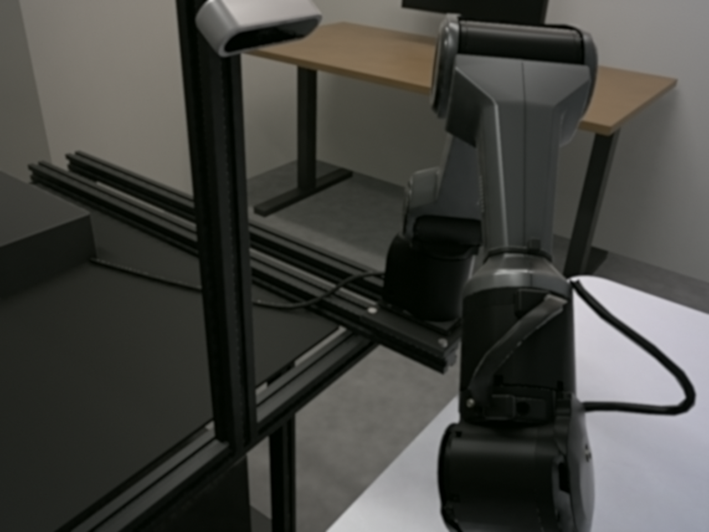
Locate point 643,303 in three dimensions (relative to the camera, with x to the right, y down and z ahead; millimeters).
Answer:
(417, 54, 932)

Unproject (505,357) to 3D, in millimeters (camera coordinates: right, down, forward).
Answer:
(64, 39, 272)

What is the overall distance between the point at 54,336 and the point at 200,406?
0.220 meters

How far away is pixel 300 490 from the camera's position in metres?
1.551

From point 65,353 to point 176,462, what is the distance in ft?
0.710

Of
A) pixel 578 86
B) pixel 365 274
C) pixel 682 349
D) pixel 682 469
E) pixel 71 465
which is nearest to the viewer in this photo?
pixel 578 86

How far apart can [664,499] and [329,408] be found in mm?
1249

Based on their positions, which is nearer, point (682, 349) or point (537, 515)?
point (537, 515)

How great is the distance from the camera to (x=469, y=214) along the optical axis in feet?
2.128

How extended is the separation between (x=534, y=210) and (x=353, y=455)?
1413 mm

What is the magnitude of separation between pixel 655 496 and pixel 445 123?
44.8 cm

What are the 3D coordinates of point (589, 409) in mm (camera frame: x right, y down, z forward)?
(119, 73, 327)

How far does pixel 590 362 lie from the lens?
2.644 feet

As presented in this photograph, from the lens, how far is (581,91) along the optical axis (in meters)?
0.375

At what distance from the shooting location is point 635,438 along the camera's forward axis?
2.274ft

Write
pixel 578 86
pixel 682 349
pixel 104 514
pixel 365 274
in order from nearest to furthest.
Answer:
pixel 578 86 < pixel 104 514 < pixel 365 274 < pixel 682 349

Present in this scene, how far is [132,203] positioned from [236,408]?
0.540 meters

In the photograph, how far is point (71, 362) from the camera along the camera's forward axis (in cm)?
70.6

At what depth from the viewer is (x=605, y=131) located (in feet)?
5.804

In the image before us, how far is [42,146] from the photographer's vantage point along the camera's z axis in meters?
1.813

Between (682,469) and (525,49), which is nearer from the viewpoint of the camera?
(525,49)

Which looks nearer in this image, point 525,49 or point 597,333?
point 525,49

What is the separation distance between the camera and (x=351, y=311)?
77.4 centimetres
